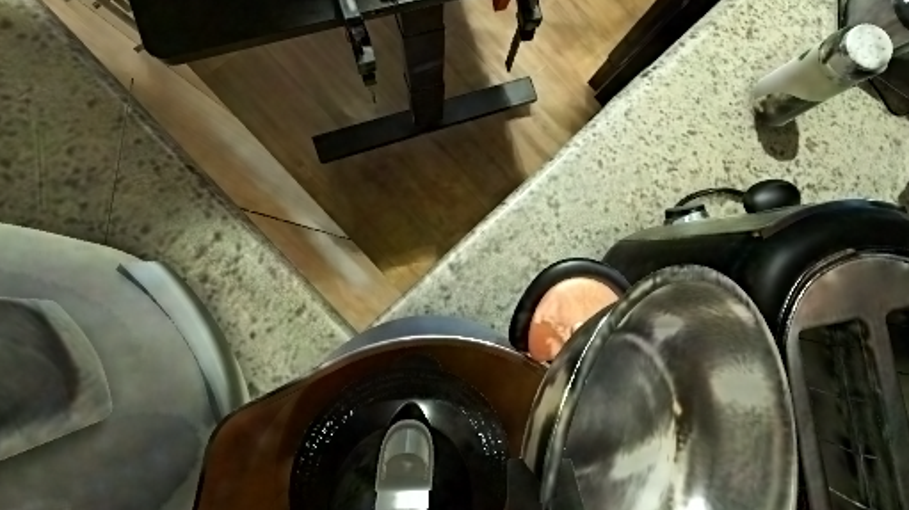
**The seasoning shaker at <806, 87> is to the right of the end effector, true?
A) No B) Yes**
B) Yes

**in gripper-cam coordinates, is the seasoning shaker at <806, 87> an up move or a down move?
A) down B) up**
B) up

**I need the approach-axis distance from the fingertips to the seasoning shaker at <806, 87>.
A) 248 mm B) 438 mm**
A) 248 mm

